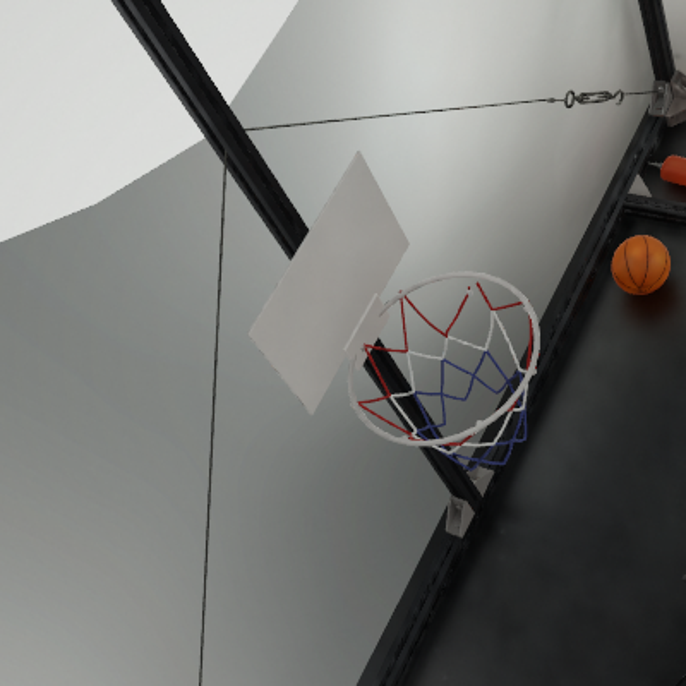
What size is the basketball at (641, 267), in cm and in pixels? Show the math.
Physical size ≈ 6.6 cm
Edges: (641, 235), (641, 294)
Size in the image = 294 − 235 = 59 px
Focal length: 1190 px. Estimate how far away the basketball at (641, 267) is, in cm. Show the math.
Distance = focal length × physical size / size in the image = 1190 × 6.6 / 59 = 133.1 cm
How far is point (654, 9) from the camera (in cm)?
137.6
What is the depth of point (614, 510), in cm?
124.9
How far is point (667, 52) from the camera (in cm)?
145.0
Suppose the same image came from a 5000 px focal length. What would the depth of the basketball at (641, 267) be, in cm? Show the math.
Distance = focal length × physical size / size in the image = 5000 × 6.6 / 59 = 559.3 cm
